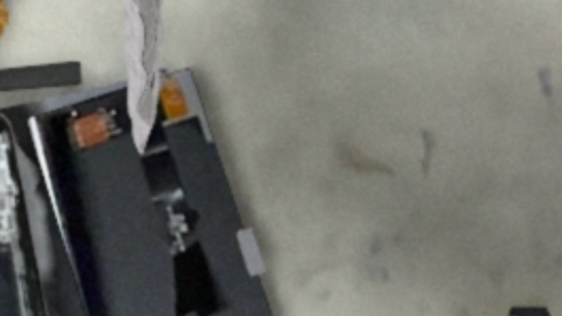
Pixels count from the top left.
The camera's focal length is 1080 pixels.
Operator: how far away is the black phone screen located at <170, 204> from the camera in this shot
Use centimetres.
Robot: 40.0
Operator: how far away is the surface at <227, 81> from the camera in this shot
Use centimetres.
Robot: 42.9
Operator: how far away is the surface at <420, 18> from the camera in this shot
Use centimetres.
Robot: 44.0
